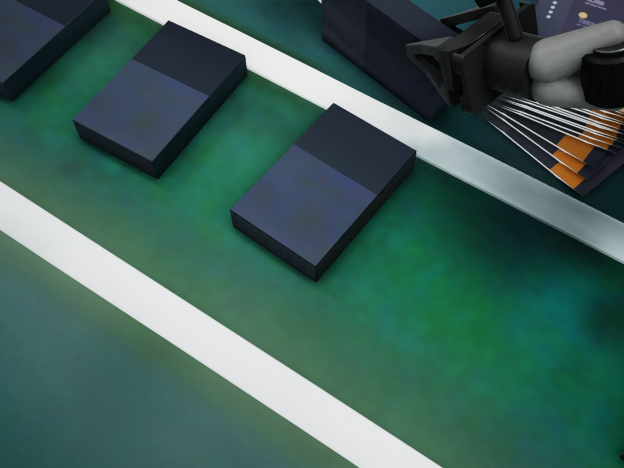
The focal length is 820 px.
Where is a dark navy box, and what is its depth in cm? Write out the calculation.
Position in the image: (178, 98)
Edges: (110, 154), (210, 39)
Size in pixels = √((210 − 110)² + (154 − 39)²) = 152 px
Actual size ≈ 17.6 cm
Distance from the camera = focal length × actual size ÷ size in pixels = 820 × 17.6 ÷ 152 = 94.9 cm
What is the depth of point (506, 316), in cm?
77.7
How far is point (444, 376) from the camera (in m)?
0.747
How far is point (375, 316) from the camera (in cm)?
77.9
